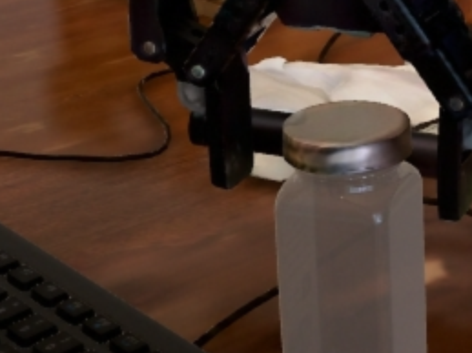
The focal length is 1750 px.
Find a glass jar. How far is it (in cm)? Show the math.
Location: (332, 282)
Edge pixels: (278, 296), (424, 291)
Apparent size = √((424 − 278)² + (296 − 291)²) = 146 px
True size ≈ 5.4 cm
Distance = focal length × true size ÷ apparent size = 1750 × 5.4 ÷ 146 = 64.7 cm
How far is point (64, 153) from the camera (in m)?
0.863
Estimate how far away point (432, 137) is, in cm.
73.1
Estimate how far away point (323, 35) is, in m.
1.024
